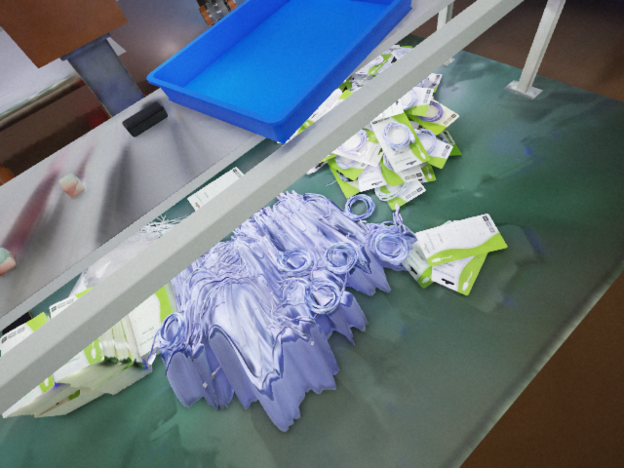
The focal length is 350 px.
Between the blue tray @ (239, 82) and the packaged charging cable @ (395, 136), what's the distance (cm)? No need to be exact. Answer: roughly 49 centimetres
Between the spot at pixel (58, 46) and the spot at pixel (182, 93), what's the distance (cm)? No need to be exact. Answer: roughly 66 centimetres
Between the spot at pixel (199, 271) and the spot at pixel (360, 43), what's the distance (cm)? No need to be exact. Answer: roughly 60 centimetres
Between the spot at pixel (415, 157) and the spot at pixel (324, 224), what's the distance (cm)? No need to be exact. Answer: roughly 31 centimetres
